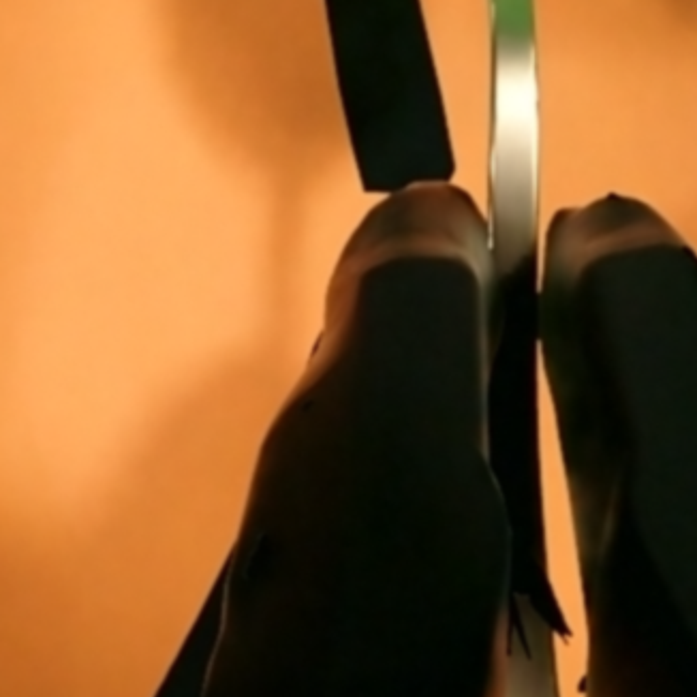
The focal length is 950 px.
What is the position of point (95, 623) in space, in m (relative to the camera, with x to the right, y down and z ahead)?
(-0.042, 0.046, 0.170)

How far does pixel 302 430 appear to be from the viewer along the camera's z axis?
0.066 meters

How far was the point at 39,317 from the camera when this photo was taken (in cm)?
17.4

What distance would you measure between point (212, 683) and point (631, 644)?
24 millimetres

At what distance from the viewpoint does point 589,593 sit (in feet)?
0.227

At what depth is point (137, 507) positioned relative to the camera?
6.77 inches

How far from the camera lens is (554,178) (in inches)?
6.49

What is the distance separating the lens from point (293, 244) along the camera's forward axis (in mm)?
170

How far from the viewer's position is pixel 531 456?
0.328ft

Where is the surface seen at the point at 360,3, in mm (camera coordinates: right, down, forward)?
(2, -63, 169)

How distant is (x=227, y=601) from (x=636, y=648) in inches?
0.95

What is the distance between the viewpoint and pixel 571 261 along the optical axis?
3.17 inches

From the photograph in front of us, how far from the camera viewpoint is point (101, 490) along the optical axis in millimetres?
173

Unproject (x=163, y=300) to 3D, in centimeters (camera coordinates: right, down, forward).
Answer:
(-3.3, -0.9, 17.2)
